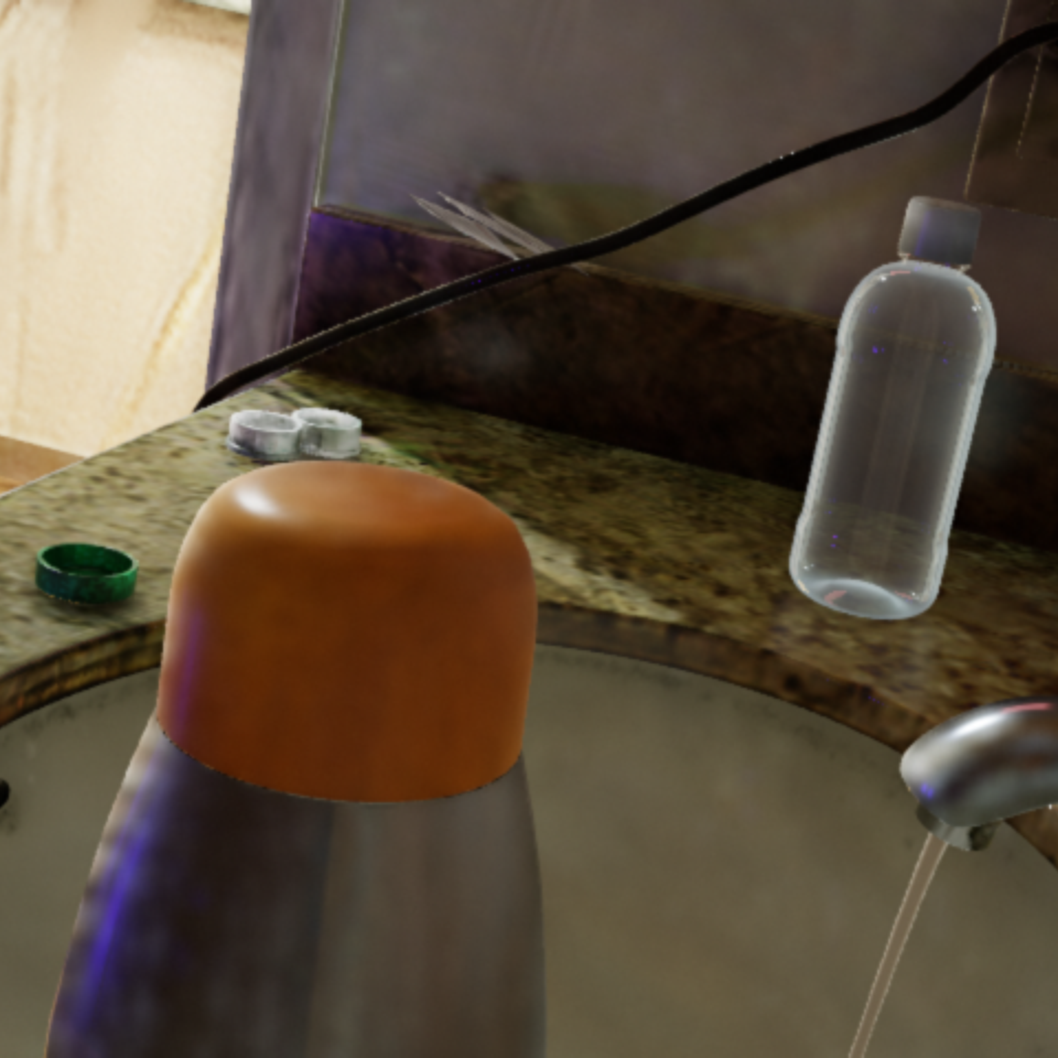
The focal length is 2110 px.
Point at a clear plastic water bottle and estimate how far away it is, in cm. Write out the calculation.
Pixel: (902, 494)
Edges: (857, 616), (933, 260)
Size in the image = √((933 - 857)² + (616 - 260)²) = 364 px
True size ≈ 14.0 cm
Distance from the camera = focal length · true size / size in the image = 2110 · 14.0 / 364 = 81.2 cm
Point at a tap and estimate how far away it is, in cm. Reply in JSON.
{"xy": [995, 746], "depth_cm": 52.2}
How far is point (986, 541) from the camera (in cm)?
96.3
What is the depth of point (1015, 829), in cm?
69.5
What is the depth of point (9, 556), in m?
0.729
